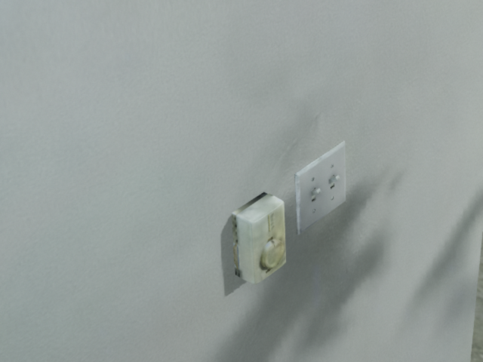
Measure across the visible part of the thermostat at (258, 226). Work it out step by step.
True size ~ 12.5 cm
Endpoints: (257, 196), (260, 281)
Size in pixels = sqrt((260 - 257)**2 + (281 - 196)**2) = 85 px
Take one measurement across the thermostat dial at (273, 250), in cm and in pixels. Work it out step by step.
True size ~ 4.4 cm
Endpoints: (265, 267), (279, 240)
Size in pixels = sqrt((279 - 265)**2 + (267 - 240)**2) = 30 px
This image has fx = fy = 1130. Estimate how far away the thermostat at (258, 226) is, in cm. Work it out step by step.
Depth = focal length * true size / size in pixels = 1130 * 12.5 / 85 = 166.2 cm
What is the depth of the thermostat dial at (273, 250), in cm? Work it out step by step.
Depth = focal length * true size / size in pixels = 1130 * 4.4 / 30 = 165.7 cm
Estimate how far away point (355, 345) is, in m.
2.03
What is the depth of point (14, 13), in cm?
119.2
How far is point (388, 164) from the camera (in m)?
1.88
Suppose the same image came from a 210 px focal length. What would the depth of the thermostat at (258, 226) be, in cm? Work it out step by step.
Depth = focal length * true size / size in pixels = 210 * 12.5 / 85 = 30.9 cm
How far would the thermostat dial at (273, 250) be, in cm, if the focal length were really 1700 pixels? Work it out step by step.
Depth = focal length * true size / size in pixels = 1700 * 4.4 / 30 = 249.3 cm
